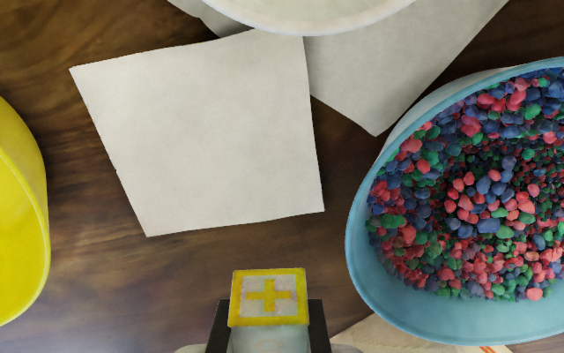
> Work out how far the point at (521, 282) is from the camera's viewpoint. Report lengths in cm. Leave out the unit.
26.7
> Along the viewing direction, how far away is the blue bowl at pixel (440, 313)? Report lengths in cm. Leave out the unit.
27.0
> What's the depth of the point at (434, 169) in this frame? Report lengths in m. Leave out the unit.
0.229
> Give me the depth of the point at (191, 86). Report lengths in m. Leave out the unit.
0.241
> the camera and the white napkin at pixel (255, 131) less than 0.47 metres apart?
Yes.
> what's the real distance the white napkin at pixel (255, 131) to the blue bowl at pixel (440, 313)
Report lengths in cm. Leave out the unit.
15.5
